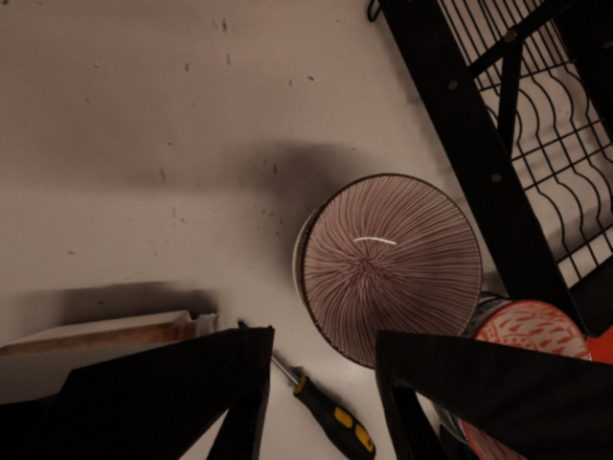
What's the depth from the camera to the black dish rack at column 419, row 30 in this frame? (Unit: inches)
8.8 in
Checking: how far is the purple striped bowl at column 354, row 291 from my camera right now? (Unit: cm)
17.6 cm
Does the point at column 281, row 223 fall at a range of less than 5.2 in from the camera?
no
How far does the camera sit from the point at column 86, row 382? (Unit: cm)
1.2 cm
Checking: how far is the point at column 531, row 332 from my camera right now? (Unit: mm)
192 mm
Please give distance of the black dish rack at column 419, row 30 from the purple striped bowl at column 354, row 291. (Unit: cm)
25.5 cm
